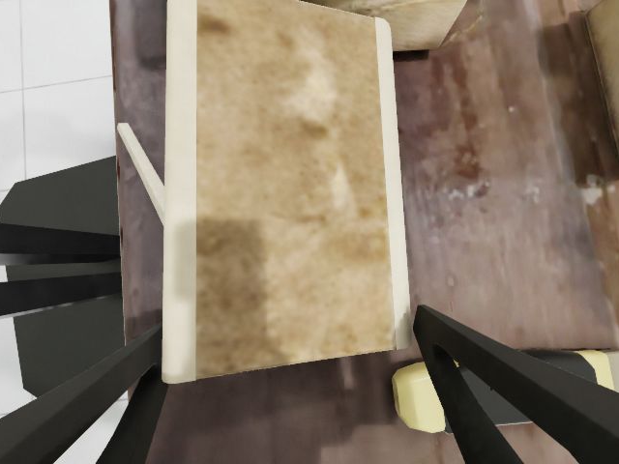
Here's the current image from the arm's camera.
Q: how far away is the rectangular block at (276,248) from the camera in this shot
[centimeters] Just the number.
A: 9.5
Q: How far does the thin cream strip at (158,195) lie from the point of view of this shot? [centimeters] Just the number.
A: 15.9
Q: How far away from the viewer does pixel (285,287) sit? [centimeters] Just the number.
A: 9.5
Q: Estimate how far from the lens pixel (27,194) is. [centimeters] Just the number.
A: 69.2
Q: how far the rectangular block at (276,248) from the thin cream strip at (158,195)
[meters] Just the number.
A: 0.108
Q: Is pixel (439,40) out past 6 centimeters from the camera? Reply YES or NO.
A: YES.
